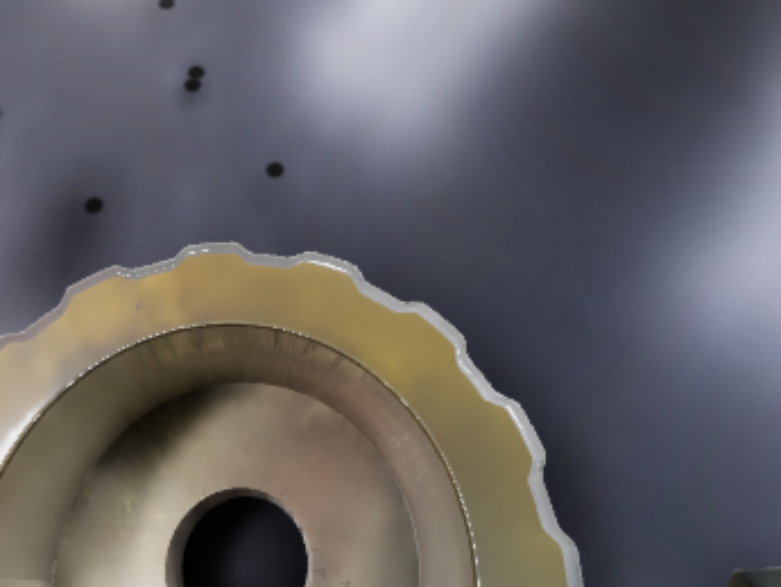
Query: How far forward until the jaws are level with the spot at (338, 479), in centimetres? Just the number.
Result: 0.6
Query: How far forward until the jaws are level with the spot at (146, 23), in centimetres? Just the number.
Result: 5.6
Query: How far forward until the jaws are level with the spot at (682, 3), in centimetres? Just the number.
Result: 5.8
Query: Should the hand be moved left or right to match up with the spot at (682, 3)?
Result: right
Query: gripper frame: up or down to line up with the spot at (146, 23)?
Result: up
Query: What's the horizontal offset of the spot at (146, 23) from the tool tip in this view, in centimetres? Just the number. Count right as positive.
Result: -2.0
